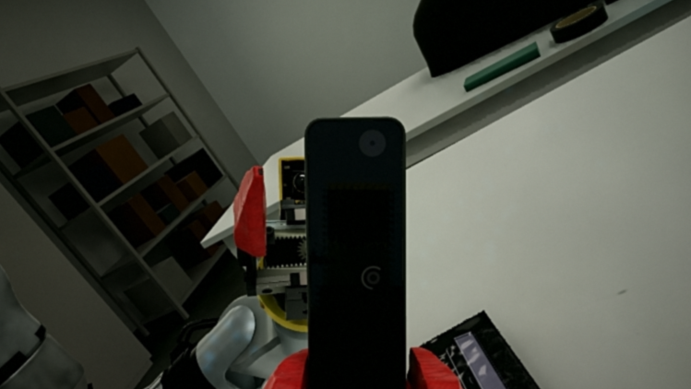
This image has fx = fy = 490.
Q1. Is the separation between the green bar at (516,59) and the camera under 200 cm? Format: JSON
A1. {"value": true}

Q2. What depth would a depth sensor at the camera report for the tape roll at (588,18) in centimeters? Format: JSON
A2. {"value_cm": 81.2}

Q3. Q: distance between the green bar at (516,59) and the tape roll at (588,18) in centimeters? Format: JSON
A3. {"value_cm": 12.5}

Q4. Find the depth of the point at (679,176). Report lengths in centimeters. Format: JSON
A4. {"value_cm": 40.6}

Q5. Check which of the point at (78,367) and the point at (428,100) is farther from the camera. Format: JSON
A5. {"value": "point at (428,100)"}

